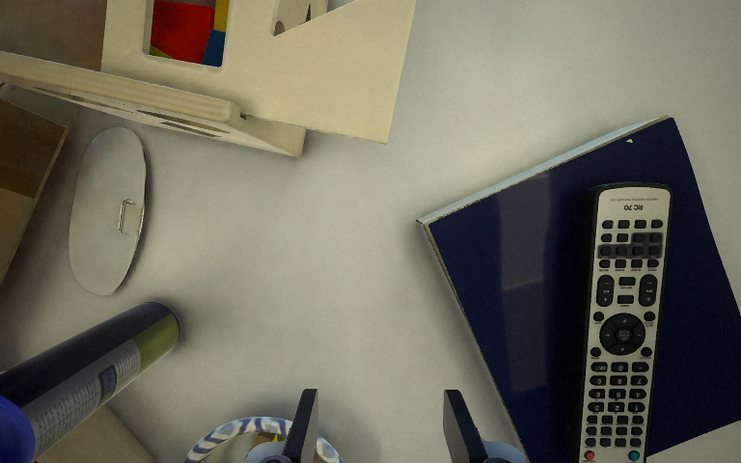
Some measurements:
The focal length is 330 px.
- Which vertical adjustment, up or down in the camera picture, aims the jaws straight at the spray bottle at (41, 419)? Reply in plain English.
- It's down.
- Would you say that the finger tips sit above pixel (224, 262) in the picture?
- No.
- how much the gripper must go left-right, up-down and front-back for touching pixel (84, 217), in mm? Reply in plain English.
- Should be 253 mm left, 70 mm up and 151 mm forward.
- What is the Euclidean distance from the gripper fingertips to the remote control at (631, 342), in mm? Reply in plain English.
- Roughly 187 mm.
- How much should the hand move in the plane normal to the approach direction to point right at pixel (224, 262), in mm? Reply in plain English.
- 134 mm left and 30 mm up, roughly.
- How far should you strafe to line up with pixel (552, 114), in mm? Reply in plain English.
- Approximately 146 mm right.
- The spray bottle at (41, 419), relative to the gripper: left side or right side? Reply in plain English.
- Left, I think.
